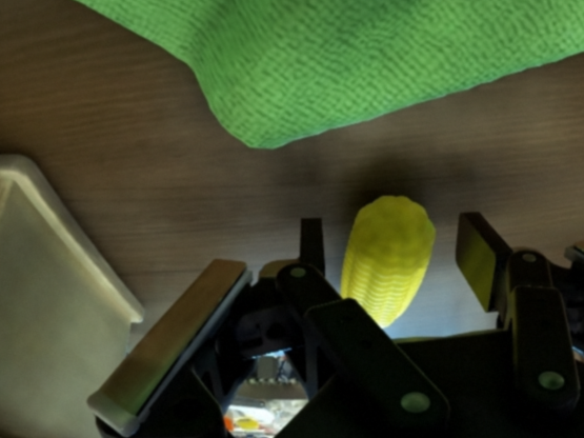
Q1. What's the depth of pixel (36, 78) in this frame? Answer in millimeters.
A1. approx. 124 mm

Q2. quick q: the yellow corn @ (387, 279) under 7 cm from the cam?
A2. no

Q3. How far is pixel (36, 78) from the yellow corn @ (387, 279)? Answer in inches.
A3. approx. 5 in

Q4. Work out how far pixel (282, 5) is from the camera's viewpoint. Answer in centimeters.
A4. approx. 9 cm

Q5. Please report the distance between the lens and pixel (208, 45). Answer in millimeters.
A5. approx. 109 mm

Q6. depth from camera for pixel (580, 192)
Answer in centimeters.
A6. approx. 17 cm

